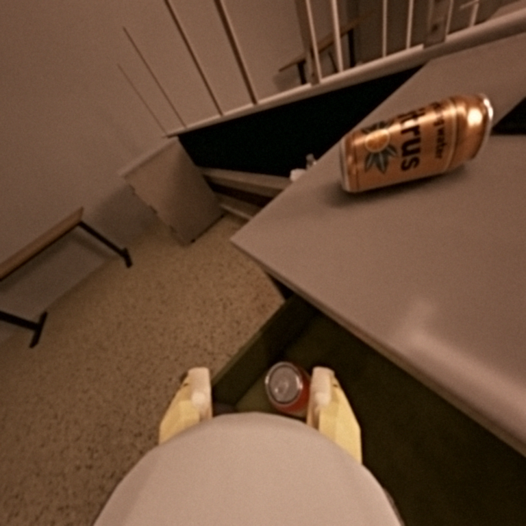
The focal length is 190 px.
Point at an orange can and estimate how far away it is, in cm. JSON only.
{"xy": [457, 128], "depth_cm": 16.4}
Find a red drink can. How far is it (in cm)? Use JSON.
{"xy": [291, 383], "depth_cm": 27.9}
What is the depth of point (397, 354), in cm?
12.7
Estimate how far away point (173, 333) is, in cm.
144.2
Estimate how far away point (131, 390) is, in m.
1.277
